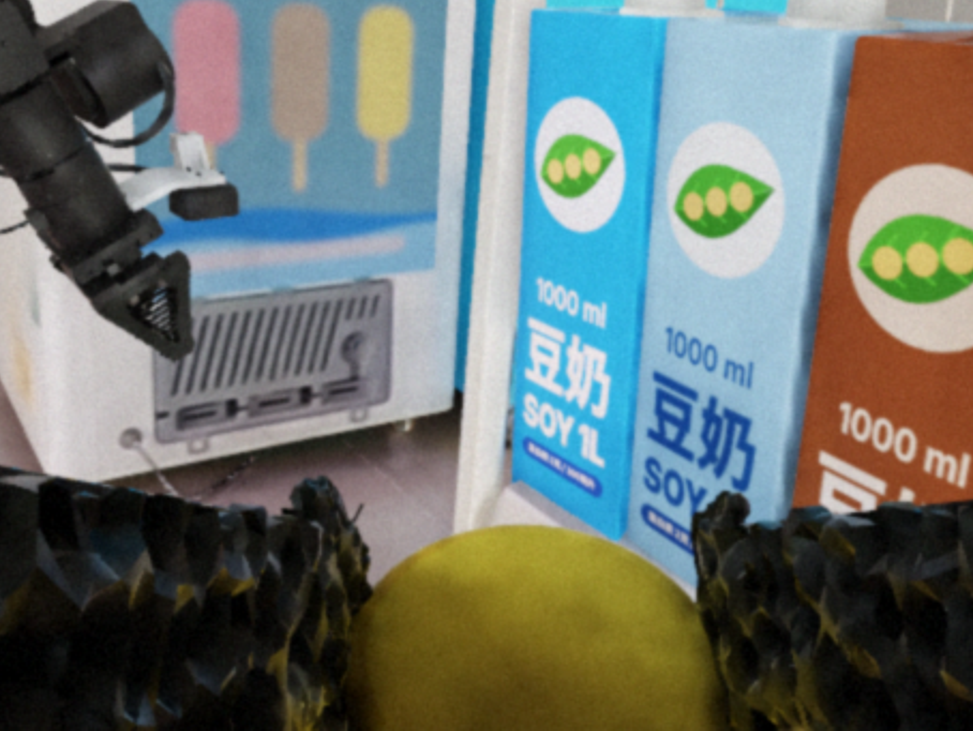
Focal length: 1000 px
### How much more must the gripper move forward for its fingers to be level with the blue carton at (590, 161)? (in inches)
10.2

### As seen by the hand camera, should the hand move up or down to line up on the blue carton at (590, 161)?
up

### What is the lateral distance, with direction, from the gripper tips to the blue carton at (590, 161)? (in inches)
right by 1.5

